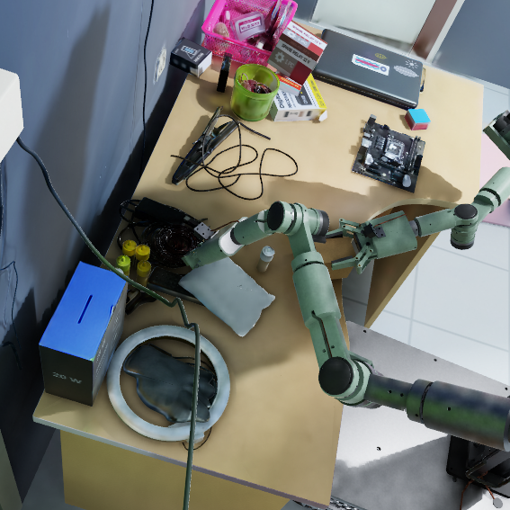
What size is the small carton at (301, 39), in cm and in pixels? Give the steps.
Actual size ~ 11.7 cm
Edges: (285, 29), (322, 52)
Size in the image = sqrt((322 - 285)**2 + (52 - 29)**2) = 44 px
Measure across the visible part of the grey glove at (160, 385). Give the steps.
Actual size ~ 11.8 cm
Edges: (149, 408), (174, 358)
Size in the image = sqrt((174 - 149)**2 + (408 - 358)**2) = 56 px
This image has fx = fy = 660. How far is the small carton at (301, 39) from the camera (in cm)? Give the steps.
Distance from the camera = focal length * actual size / size in the image = 660 * 11.7 / 44 = 175.5 cm
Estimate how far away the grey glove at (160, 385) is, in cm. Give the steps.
Distance from the camera = focal length * actual size / size in the image = 660 * 11.8 / 56 = 139.1 cm
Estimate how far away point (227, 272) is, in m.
1.49
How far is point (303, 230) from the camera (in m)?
1.15
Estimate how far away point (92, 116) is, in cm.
129.2
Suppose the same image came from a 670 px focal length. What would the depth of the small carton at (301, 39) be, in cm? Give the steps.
Distance from the camera = focal length * actual size / size in the image = 670 * 11.7 / 44 = 178.2 cm
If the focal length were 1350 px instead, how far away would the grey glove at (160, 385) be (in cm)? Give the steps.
Distance from the camera = focal length * actual size / size in the image = 1350 * 11.8 / 56 = 284.5 cm
